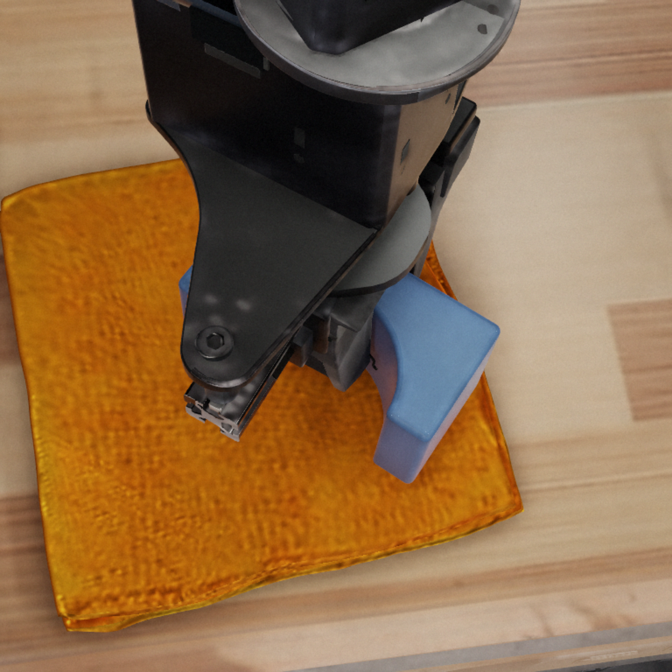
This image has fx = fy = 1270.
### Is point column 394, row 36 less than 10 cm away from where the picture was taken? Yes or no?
no

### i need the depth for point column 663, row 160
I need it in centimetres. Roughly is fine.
~33 cm

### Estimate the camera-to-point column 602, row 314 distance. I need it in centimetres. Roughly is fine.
~31 cm

